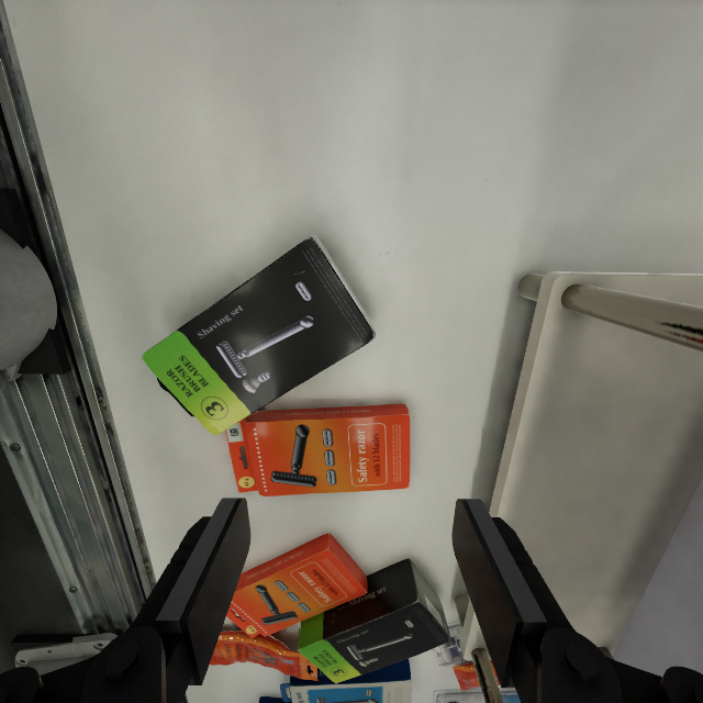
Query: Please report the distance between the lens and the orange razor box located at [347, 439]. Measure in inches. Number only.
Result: 13.2
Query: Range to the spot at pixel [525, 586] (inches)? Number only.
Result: 2.8
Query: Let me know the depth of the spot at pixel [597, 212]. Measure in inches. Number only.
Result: 11.2
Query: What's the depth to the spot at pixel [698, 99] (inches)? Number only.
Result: 10.1
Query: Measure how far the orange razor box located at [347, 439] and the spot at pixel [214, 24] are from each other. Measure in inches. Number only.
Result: 14.6
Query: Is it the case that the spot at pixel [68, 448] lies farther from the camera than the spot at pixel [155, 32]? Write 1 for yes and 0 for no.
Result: 1
